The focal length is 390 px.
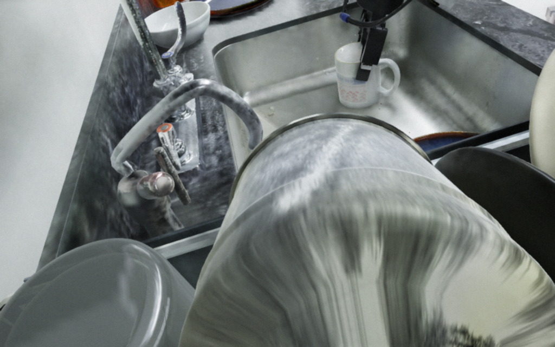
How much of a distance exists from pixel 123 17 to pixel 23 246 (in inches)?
20.19

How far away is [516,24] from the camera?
569mm

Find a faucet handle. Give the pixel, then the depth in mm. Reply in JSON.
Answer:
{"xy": [165, 129], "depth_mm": 432}

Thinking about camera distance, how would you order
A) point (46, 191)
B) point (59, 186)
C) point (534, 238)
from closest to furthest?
point (534, 238) < point (46, 191) < point (59, 186)

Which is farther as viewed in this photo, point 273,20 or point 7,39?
point 273,20

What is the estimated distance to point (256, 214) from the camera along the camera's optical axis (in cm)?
7.7

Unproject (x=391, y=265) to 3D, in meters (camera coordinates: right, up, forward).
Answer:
(0.018, -0.015, 0.062)

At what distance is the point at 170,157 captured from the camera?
0.34 meters

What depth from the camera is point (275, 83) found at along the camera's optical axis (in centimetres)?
83.1

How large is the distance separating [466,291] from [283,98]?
77.7 cm

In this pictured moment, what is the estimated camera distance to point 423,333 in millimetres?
66

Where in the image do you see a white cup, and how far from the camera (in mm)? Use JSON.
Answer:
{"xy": [352, 89], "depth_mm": 717}

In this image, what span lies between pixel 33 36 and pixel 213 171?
0.22 metres

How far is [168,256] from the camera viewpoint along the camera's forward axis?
0.547 ft

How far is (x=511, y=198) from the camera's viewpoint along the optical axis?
4.18 inches

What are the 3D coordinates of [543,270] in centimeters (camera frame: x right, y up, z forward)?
(4.3, -1.6, 6.3)

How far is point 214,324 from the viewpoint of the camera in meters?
0.07

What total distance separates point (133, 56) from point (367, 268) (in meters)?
0.66

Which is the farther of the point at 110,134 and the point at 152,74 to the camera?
the point at 152,74
